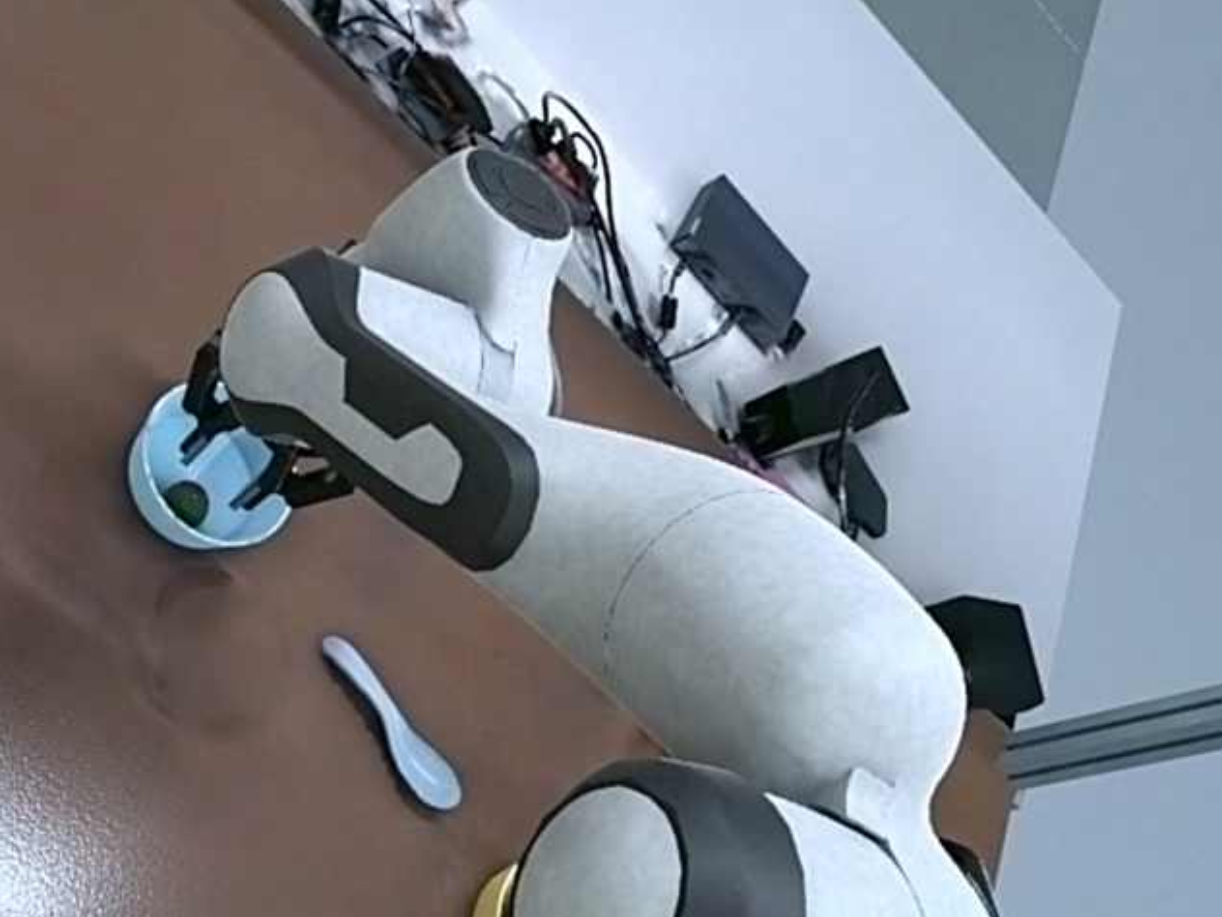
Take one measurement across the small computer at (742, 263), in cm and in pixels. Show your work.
Real size: about 15.4 cm
Endpoints: (691, 205), (792, 320)
Apparent size = sqrt((792 - 691)^2 + (320 - 205)^2) = 153 px
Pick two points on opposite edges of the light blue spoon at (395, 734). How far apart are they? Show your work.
Real size: about 15.0 cm
Endpoints: (323, 644), (453, 806)
Apparent size = sqrt((453 - 323)^2 + (806 - 644)^2) = 208 px
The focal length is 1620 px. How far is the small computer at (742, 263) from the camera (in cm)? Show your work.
Distance from the camera = focal length * real size / apparent size = 1620 * 15.4 / 153 = 163.1 cm
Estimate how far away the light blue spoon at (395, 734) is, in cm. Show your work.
Distance from the camera = focal length * real size / apparent size = 1620 * 15.0 / 208 = 116.8 cm
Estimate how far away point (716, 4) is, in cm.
180.0
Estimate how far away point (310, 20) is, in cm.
137.7
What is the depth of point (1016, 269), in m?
2.014
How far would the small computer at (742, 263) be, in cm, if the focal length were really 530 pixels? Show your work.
Distance from the camera = focal length * real size / apparent size = 530 * 15.4 / 153 = 53.3 cm
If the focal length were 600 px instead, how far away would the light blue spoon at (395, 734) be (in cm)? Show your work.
Distance from the camera = focal length * real size / apparent size = 600 * 15.0 / 208 = 43.3 cm
